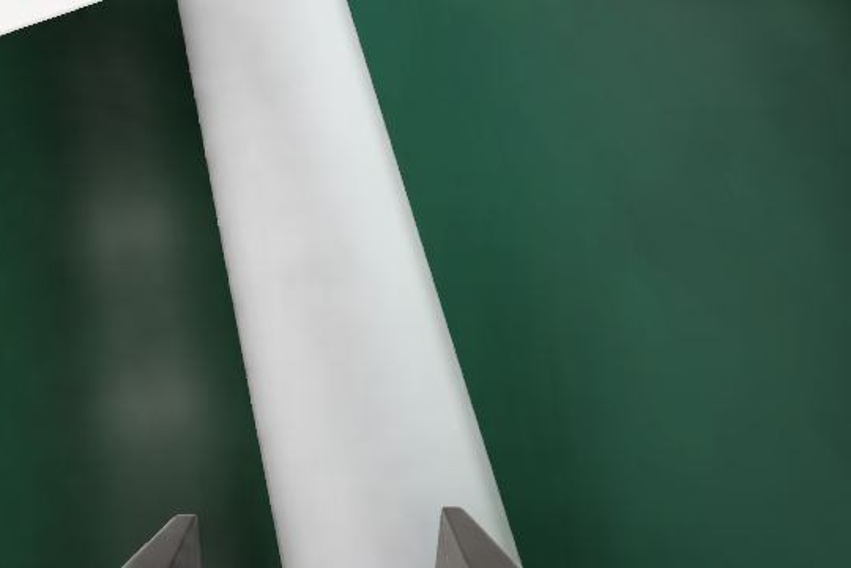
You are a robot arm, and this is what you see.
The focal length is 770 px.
point (766, 472) sideways distance from gripper = 4 in right
point (680, 215) lateral side relative to the gripper = Right
estimated depth of point (766, 472) = 6 in
